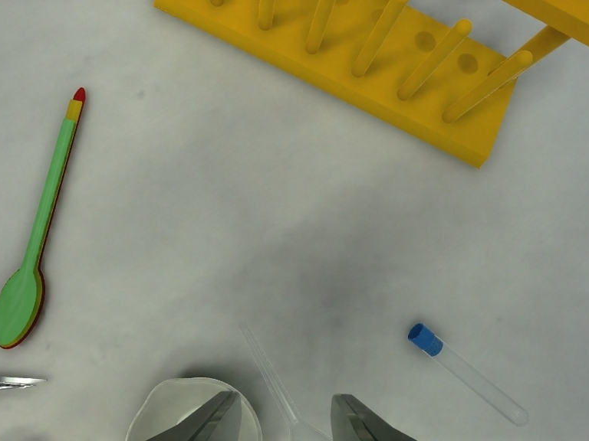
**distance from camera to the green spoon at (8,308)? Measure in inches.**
About 8.0 inches.

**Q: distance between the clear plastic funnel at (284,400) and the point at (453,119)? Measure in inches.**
About 7.6 inches.

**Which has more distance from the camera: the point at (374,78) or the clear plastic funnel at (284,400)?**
The point at (374,78).

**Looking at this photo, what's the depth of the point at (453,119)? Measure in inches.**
About 9.6 inches.

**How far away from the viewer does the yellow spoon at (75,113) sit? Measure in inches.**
About 8.9 inches.

